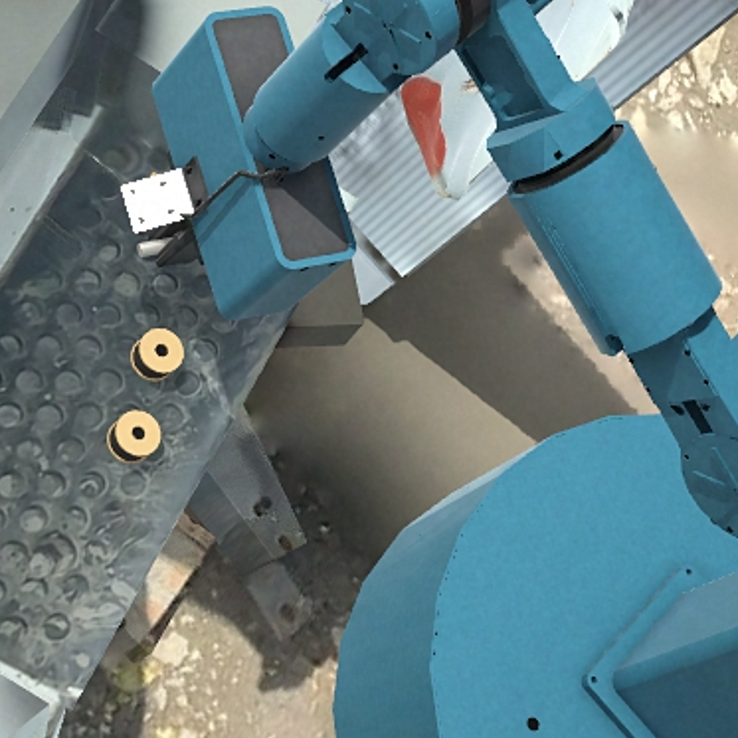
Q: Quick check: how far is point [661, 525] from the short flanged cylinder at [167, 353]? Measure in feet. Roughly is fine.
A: about 3 ft
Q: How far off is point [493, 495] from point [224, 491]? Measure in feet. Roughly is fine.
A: about 1 ft
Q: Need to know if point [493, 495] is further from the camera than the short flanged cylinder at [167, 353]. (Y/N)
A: Y
